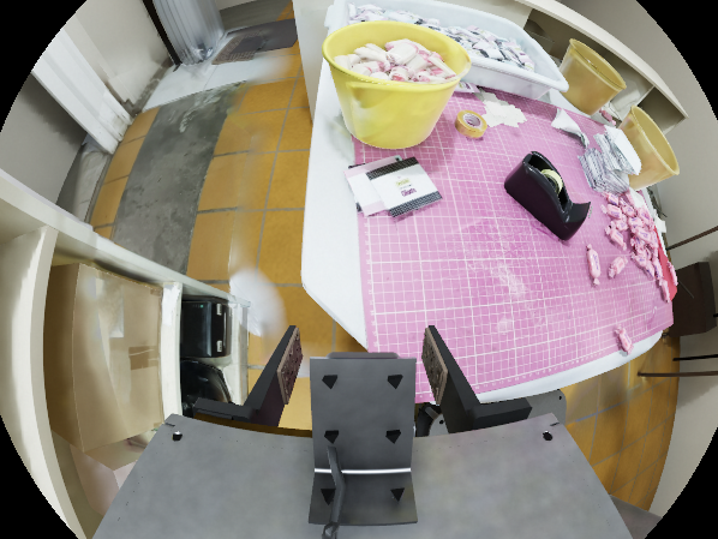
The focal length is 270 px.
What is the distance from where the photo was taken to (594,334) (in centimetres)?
24.9

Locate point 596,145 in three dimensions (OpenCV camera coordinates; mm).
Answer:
(466, -247, 338)

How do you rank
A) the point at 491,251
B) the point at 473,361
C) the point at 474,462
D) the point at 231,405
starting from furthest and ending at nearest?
the point at 491,251
the point at 473,361
the point at 231,405
the point at 474,462

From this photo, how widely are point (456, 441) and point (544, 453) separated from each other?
32 millimetres

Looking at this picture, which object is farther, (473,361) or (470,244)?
(470,244)

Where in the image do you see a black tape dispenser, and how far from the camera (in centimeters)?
(544,196), 25.1 centimeters

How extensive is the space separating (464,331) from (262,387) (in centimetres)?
20.9

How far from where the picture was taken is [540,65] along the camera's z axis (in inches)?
12.57

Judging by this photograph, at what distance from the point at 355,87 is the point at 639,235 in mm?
471

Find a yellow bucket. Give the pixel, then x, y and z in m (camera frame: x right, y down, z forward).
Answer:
(374, 100), at (0.014, -0.163, 0.221)

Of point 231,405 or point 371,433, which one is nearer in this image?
point 371,433

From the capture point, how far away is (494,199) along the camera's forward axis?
0.292 m

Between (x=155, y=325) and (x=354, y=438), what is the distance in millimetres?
620

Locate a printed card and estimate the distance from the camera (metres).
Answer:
[392,179], 0.289 metres

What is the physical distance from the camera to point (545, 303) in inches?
10.23

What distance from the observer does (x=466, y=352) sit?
0.808 ft

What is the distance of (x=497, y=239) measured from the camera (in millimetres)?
278

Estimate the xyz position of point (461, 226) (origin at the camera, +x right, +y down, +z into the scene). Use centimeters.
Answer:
(11.5, -4.9, 28.1)

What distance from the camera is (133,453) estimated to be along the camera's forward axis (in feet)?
1.156

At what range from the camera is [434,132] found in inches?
12.46

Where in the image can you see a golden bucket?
(644, 178)
